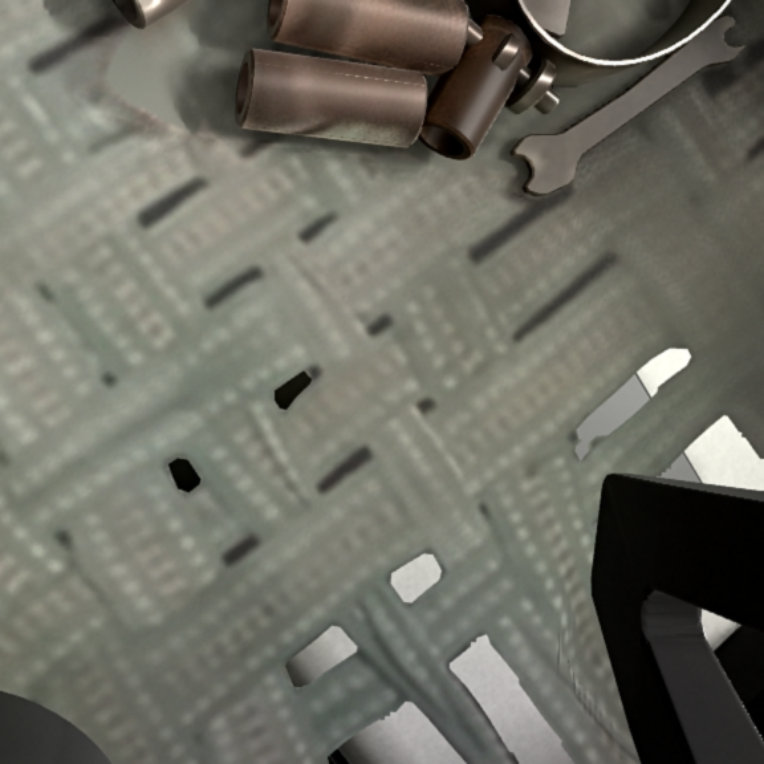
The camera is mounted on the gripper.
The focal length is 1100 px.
What move in the gripper's own frame would carry the fingertips to the metal socket at [324, 93]? Right by 32 mm, up by 18 mm and forward by 284 mm.
From the wrist camera view, is the small spanner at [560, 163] on the gripper's left side? Write 1 for yes and 0 for no. 0
How far does the TCP still need to travel forward to reach the level of the small spanner? About 320 mm.
Which direction and how far sideways to align the fingertips with the spot at [641, 206]? Right by 161 mm.
